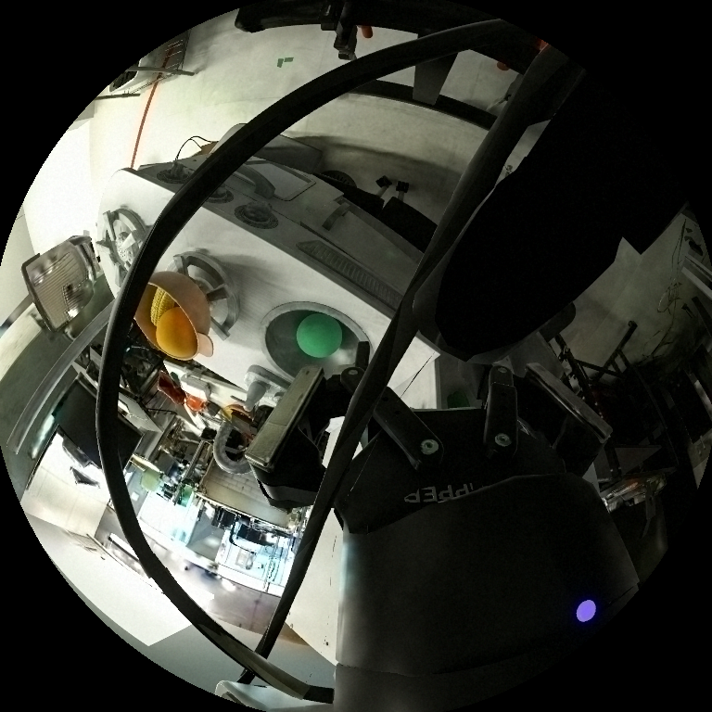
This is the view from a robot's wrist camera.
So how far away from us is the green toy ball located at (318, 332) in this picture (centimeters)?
Roughly 32.4cm.
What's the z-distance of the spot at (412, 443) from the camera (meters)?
Roughly 0.072m.
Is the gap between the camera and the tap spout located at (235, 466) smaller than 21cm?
No.
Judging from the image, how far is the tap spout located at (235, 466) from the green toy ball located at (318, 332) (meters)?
Roughly 0.228m.
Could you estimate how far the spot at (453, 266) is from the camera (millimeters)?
Roughly 20mm.
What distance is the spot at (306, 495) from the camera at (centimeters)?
Roughly 7.2cm.
